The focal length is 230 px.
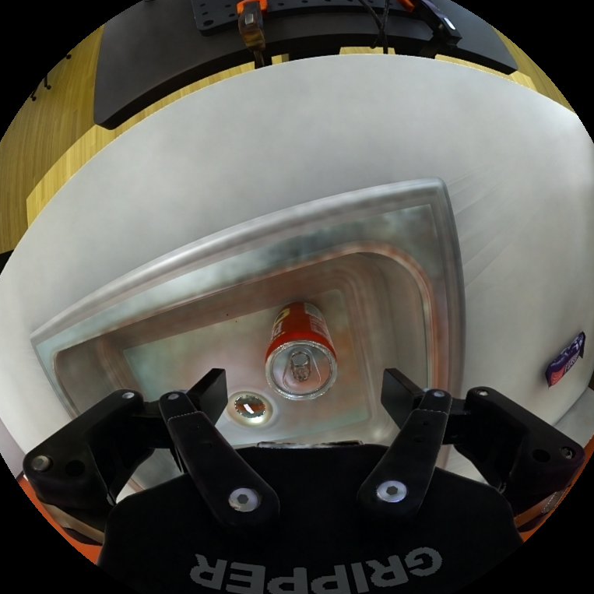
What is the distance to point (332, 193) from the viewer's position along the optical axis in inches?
4.98

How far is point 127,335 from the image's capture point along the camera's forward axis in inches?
10.23

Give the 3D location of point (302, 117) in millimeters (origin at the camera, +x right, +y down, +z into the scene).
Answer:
(3, -113, 114)

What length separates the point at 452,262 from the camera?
0.437 ft

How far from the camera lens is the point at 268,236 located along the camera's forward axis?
0.131m

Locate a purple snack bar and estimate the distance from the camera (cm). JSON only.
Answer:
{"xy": [546, 372], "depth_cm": 15.4}

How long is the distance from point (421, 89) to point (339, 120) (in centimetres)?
8.0

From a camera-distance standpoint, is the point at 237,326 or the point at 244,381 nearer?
the point at 237,326

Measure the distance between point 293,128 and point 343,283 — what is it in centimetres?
17.0

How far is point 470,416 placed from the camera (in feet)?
0.197

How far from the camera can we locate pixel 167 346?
270 mm

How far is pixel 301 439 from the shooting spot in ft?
1.007

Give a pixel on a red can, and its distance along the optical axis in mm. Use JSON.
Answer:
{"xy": [297, 370], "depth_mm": 162}

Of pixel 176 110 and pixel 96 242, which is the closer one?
pixel 176 110

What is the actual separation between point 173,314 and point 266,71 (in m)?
0.259

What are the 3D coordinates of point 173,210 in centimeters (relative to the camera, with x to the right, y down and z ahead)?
(-8.0, -5.6, 12.8)

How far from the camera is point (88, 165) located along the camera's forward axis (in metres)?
0.114

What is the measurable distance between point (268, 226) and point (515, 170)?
8.71 inches

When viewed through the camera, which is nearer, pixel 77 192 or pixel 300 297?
pixel 77 192
